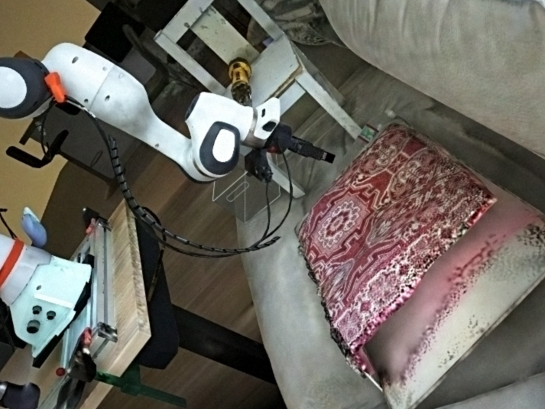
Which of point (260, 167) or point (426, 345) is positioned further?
point (260, 167)

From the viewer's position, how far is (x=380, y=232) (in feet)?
2.66

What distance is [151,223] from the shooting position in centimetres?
86.6

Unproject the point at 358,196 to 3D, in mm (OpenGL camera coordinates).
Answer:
(175, 17, -932)

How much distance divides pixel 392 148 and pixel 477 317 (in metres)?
0.39

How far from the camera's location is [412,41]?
69.4cm

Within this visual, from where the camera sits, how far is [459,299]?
2.259 feet

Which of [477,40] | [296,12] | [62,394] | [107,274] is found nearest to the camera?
[477,40]

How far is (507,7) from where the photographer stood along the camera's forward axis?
46.2 centimetres

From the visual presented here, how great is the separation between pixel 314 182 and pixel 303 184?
0.05 meters

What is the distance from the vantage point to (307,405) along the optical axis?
3.031ft

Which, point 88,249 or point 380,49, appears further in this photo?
point 88,249

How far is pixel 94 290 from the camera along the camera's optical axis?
96.3cm

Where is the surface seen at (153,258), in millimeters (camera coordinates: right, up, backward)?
(-297, -134, -1157)

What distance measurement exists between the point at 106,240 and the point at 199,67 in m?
0.54

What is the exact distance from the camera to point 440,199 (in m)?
0.74

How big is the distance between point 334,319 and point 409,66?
0.43 m
